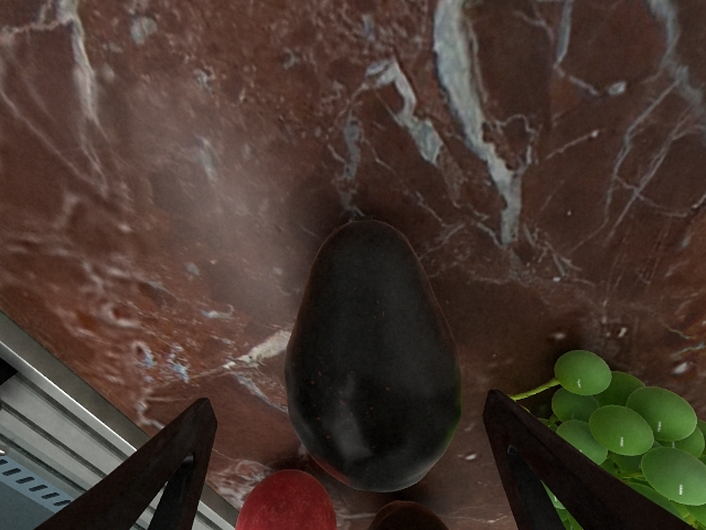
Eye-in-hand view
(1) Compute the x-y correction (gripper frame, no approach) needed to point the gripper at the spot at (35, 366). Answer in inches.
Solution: 6.3 inches to the left; 1.3 inches down.
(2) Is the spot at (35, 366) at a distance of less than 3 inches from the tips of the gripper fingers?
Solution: Nope.
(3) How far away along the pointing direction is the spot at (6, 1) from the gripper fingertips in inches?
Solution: Roughly 2.0 inches.
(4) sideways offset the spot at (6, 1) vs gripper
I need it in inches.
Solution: 4.1 inches to the left.
